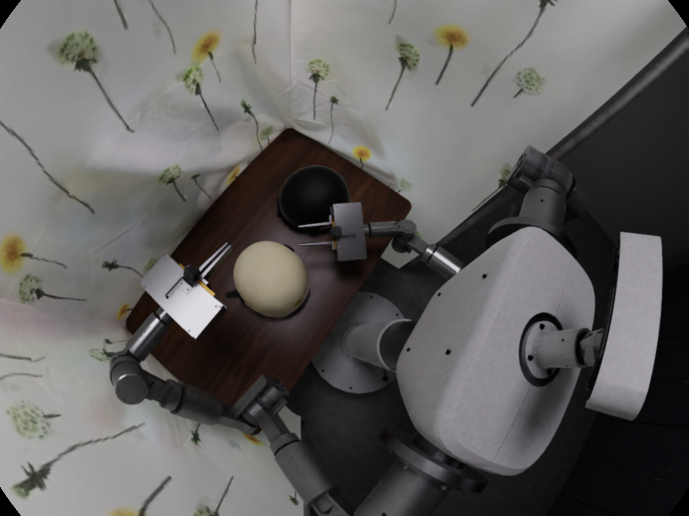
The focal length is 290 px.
How far from the camera would you say the point at column 471, row 271 is (inches)? Tell me briefly. Answer: Close to 15.6 inches.
How much distance separates the camera from the point at column 258, row 321 (inches)? Tell me briefly. Answer: 33.9 inches from the camera.
distance camera the cream helmet near column 285, row 278
Measure in inches. Tell me briefly. Answer: Roughly 30.1 inches from the viewpoint.
The point at column 553, row 200 or the point at column 447, row 349, farther from camera? Tell me briefly. Answer: Probably the point at column 553, row 200.
Tell me the distance from the viewpoint to the point at column 412, row 340. Measure in inches. Tell me briefly. Answer: Somewhere near 17.7 inches.
